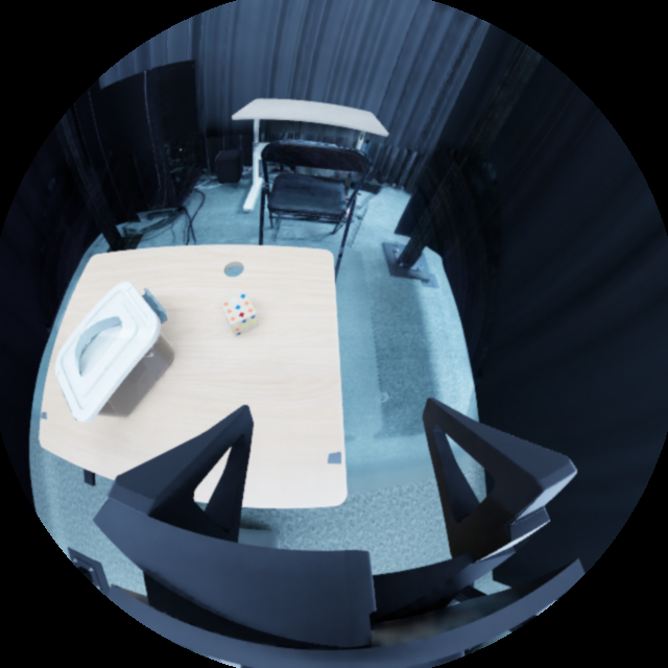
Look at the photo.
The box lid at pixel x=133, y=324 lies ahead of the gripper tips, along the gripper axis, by 19.7cm.
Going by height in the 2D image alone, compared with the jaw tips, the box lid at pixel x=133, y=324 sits higher.
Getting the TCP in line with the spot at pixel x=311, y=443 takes 3.8cm to the left and 27.2cm down.
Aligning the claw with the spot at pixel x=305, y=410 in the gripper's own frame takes 4.9cm to the left and 23.2cm down.
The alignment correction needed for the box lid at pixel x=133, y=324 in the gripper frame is 32.5cm to the left and 2.8cm down.
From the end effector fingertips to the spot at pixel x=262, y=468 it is 35.1cm.
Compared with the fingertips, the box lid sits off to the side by 32.5cm to the left.
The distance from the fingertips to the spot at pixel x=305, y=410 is 34.0cm.
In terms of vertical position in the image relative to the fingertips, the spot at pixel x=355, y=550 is further down.
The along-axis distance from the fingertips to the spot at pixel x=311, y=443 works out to 19.7cm.
